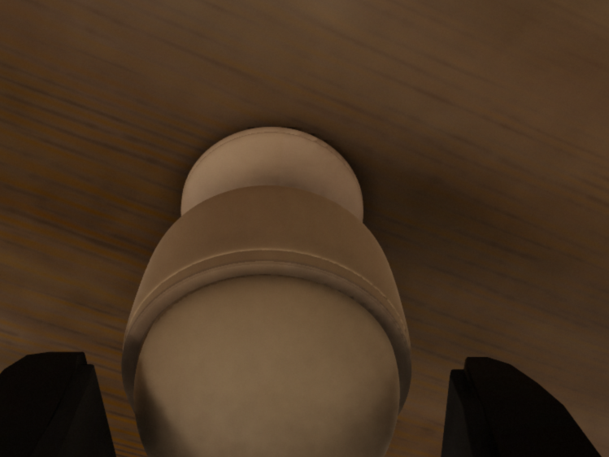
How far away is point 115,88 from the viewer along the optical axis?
5.63 inches

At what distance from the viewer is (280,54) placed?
0.14 metres

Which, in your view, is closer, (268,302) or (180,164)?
(268,302)

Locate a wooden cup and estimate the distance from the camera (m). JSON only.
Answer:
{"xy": [271, 179], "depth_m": 0.142}

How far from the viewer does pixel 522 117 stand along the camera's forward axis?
0.15 m

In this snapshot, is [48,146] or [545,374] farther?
[545,374]

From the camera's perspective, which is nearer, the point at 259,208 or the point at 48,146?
the point at 259,208

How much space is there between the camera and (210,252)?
4.00 inches

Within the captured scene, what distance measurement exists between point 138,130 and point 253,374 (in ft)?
0.25

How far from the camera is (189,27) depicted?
137 mm

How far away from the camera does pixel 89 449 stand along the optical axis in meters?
0.09

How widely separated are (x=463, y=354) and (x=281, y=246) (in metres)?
0.10

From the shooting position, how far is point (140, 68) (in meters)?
0.14

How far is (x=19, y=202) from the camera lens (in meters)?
0.16

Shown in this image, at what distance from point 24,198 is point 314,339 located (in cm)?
9.4

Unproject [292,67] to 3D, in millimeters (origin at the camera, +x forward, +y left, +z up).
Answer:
(141, 3, 33)

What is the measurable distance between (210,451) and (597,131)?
0.11m

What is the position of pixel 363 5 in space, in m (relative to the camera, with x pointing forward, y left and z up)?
(0.135, -0.012, 0.044)
